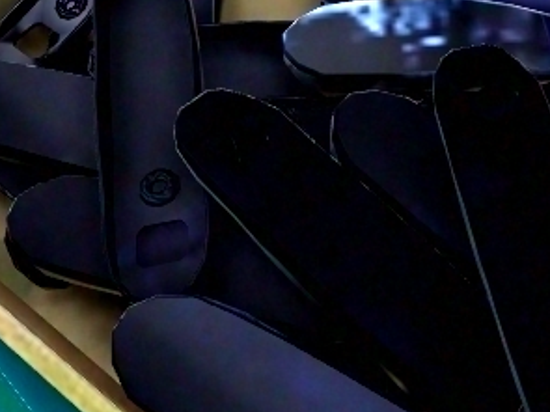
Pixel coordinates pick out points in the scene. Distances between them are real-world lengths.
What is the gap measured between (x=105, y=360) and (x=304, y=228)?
79 millimetres

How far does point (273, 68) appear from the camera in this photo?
262 millimetres

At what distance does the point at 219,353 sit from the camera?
182 millimetres

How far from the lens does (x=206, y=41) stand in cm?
26.6

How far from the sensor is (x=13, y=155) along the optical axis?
24.2 centimetres

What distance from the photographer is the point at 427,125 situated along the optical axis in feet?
0.687

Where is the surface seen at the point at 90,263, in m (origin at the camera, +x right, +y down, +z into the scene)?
(-0.045, 0.014, 0.219)

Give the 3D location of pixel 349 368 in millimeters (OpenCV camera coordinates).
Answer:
(19, 40, 216)

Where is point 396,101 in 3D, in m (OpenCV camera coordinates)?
(0.030, -0.026, 0.212)

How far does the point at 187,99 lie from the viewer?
23.3 cm

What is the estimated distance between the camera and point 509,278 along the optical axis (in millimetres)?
178

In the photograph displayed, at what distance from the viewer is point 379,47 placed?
23.6 cm

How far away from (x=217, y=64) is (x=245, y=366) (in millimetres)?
113

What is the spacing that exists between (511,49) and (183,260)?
105mm

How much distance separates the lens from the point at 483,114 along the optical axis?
0.200 m
